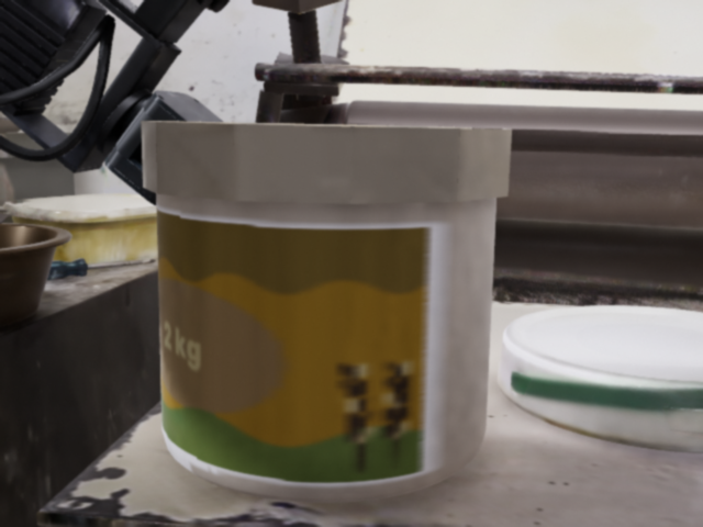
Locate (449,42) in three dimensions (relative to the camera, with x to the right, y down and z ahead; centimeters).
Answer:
(10.7, -24.1, 83.2)

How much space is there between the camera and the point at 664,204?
572 mm

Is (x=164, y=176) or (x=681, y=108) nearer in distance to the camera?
(x=164, y=176)

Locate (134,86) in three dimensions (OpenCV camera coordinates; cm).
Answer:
(-13.3, -10.9, 46.8)

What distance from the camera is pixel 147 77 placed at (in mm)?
475

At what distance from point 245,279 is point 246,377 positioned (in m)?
0.036

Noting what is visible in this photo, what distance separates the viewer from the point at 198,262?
0.285 meters

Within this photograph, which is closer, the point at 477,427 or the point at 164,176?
the point at 164,176

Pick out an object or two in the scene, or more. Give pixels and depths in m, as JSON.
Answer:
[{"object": "blue handled screwdriver", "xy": [68, 270], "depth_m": 0.799}, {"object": "large white bucket", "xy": [293, 363], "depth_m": 0.275}]

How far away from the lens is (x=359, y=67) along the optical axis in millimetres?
565

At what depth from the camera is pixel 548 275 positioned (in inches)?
24.64

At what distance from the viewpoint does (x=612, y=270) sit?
61.9cm

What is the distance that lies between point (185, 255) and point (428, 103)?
1.214 feet

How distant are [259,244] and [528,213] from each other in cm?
37.5

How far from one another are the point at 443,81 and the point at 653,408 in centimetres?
29.8

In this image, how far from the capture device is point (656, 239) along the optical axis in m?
0.625

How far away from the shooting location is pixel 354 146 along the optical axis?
0.841 ft

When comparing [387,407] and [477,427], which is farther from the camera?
[477,427]
